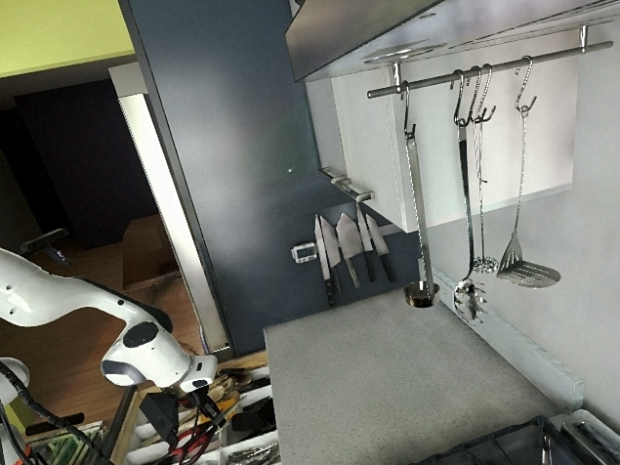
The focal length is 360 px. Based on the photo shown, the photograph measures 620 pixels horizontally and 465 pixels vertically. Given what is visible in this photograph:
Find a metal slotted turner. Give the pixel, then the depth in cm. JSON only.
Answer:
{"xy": [517, 251], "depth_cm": 60.3}

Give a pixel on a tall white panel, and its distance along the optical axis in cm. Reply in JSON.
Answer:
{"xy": [168, 207], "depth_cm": 113.9}

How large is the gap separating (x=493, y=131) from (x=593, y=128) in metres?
0.162

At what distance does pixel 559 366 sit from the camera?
766 mm

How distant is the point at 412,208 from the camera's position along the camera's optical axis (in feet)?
1.920

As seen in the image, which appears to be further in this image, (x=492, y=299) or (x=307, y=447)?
(x=492, y=299)

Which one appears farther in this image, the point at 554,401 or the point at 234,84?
the point at 234,84

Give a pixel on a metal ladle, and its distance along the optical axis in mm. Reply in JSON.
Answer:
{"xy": [420, 294], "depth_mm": 594}

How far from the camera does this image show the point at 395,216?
629mm

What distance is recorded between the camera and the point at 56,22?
5.722 feet

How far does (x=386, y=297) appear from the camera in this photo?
1.336m

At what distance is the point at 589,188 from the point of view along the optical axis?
0.602 m

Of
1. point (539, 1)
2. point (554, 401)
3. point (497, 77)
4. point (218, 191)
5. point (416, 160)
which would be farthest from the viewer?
point (218, 191)

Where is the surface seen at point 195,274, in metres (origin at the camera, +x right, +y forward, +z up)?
(-0.388, 1.226, -0.144)

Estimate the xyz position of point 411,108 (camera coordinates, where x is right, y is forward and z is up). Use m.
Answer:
(0.153, 0.533, 0.186)

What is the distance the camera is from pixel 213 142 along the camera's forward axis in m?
1.088

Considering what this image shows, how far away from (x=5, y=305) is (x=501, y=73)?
3.153 ft

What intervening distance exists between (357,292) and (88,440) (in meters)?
0.896

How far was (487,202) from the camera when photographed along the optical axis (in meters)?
0.608

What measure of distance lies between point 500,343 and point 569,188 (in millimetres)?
496
